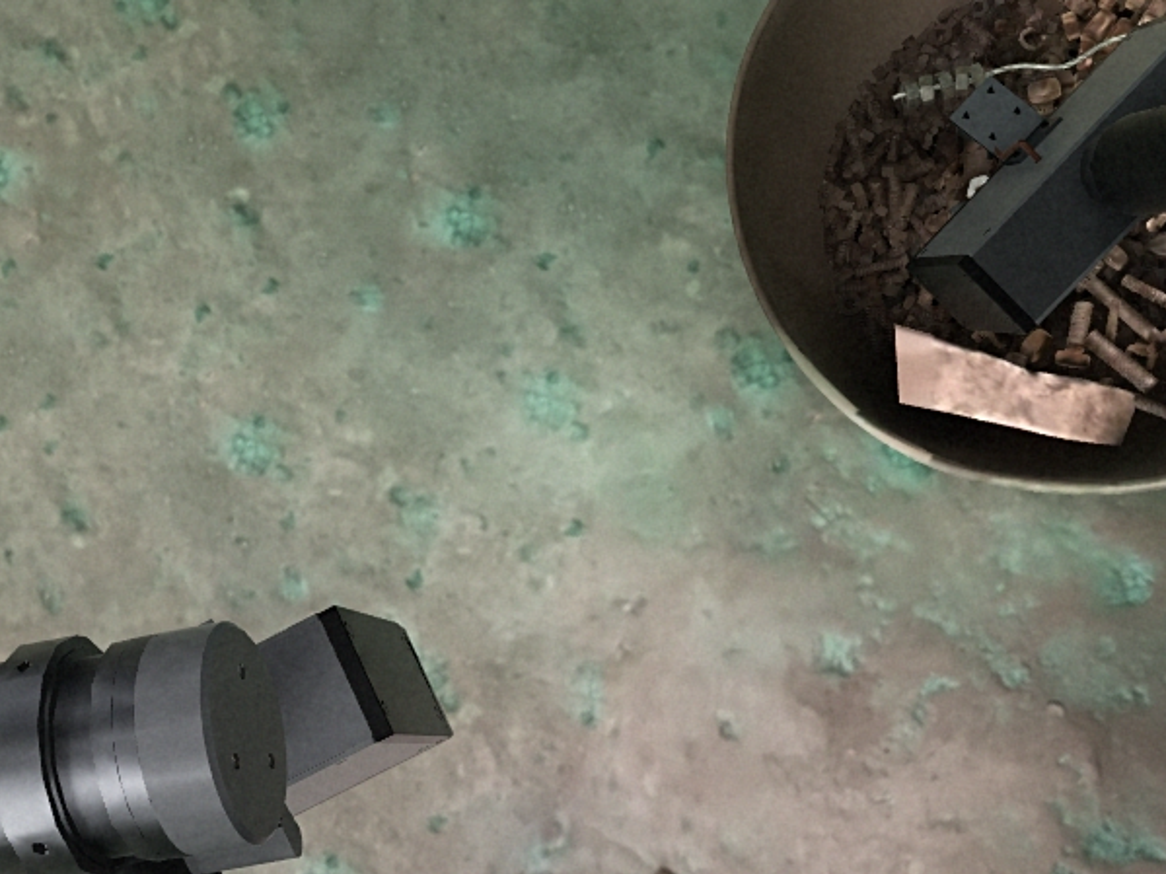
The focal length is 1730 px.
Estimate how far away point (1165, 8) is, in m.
0.92
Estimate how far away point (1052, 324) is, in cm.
93.3
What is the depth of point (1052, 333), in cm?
93.0
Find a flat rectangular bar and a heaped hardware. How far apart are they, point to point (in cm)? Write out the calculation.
Flat rectangular bar: pixel (1020, 401), depth ≈ 90.8 cm
Heaped hardware: pixel (845, 158), depth ≈ 96.1 cm
Offset in the image plane ≈ 16.1 cm
Depth offset = 96.1 - 90.8 = 5.3 cm
Total distance = sqrt(offset in the image plane^2 + depth offset^2) = sqrt(16.1^2 + 5.3^2) = 16.9 cm
